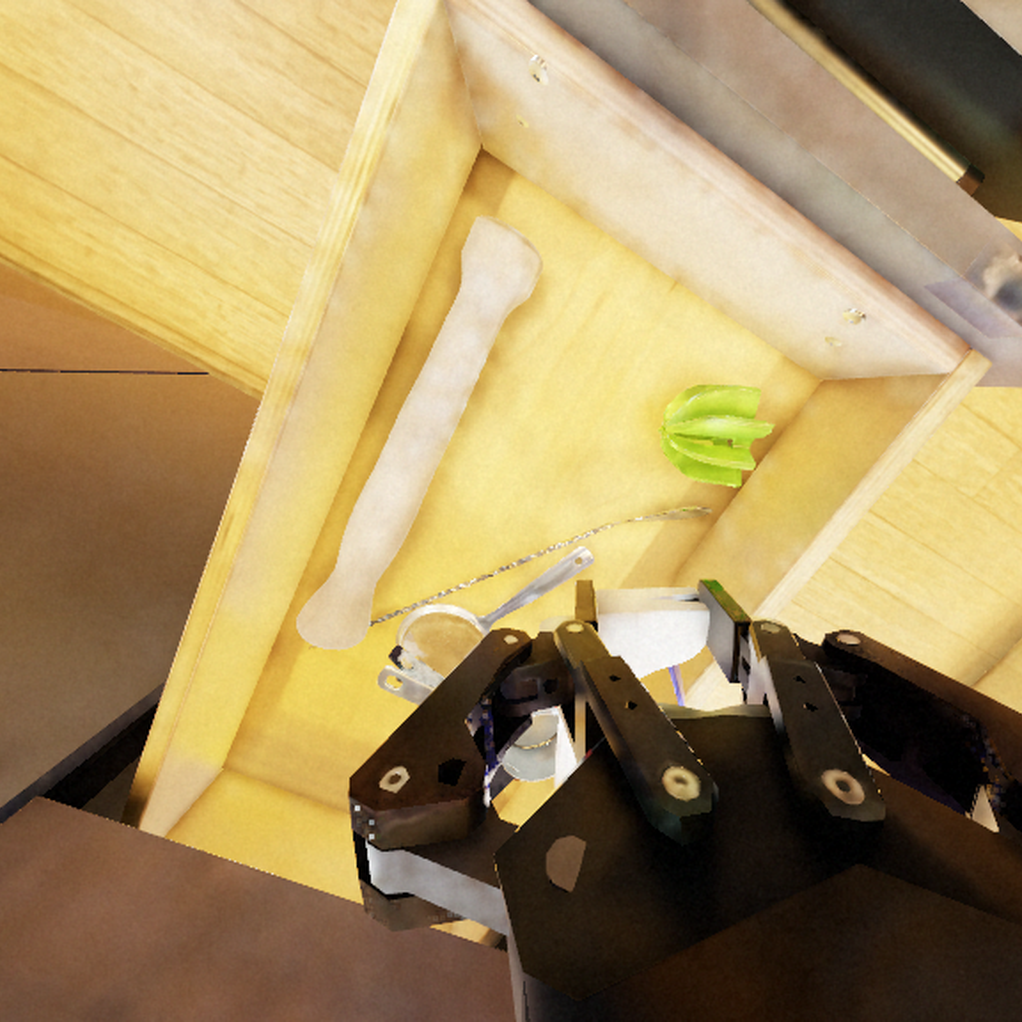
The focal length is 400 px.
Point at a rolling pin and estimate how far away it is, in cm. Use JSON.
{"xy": [508, 283], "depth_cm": 20.5}
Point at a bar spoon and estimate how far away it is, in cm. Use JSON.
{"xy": [662, 517], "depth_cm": 28.0}
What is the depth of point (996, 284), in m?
0.14
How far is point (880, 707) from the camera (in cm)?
10.6
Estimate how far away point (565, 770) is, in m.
0.18
